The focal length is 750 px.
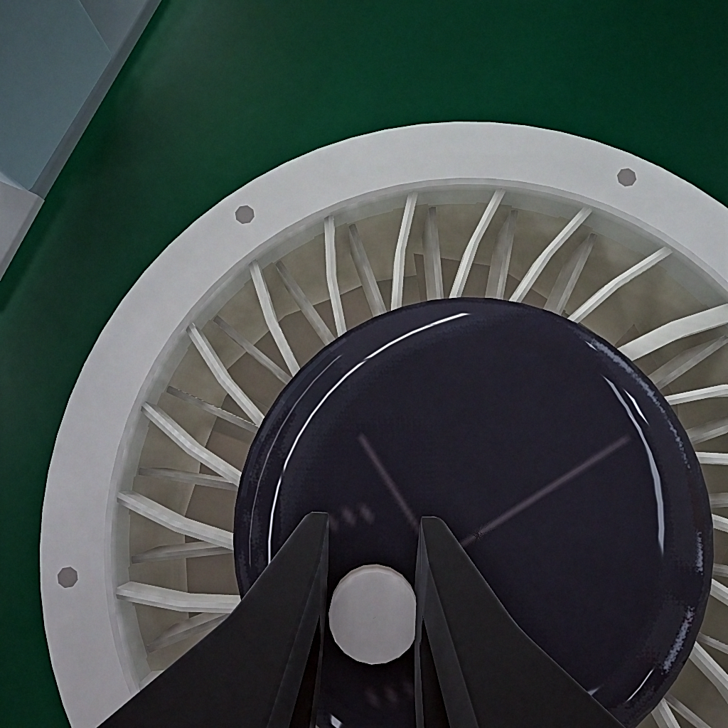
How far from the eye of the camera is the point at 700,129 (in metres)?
0.20

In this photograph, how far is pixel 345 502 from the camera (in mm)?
122

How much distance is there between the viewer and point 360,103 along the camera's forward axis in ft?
0.67

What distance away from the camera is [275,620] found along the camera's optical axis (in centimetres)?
7.8

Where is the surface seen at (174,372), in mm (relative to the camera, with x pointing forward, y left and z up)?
(137, 34, -1)

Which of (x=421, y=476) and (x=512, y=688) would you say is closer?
(x=512, y=688)

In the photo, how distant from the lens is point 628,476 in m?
0.12

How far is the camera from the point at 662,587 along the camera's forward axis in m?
0.12

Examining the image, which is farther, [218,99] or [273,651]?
[218,99]

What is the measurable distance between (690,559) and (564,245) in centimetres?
6.4

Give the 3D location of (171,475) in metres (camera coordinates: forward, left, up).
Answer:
(0.135, 0.034, -0.020)

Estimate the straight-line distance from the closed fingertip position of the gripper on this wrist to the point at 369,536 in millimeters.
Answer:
6

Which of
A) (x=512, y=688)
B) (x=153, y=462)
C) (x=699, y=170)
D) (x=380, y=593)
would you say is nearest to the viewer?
(x=512, y=688)

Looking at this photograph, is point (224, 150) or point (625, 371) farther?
point (224, 150)

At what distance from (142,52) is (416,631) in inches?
6.72

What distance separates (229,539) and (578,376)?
6.4 centimetres

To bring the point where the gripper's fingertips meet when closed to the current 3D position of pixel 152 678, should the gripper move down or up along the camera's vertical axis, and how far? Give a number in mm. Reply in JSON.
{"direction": "down", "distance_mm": 24}

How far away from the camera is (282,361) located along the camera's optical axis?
0.17 metres

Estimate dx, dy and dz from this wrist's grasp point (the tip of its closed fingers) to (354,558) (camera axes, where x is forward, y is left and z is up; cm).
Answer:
(0.5, 0.3, -0.3)

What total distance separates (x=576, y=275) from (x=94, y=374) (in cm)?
8.8

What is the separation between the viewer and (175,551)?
0.441ft

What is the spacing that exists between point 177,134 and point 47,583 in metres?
0.13

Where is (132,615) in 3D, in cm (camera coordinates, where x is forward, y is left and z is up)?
(12.8, 3.9, -4.3)

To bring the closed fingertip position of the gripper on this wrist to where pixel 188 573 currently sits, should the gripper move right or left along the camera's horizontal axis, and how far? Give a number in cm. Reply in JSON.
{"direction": "left", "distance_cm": 3.8}

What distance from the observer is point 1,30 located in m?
0.16

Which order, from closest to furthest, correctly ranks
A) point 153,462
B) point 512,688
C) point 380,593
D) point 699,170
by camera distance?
point 512,688, point 380,593, point 153,462, point 699,170

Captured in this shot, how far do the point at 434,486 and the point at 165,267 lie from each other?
0.06 meters
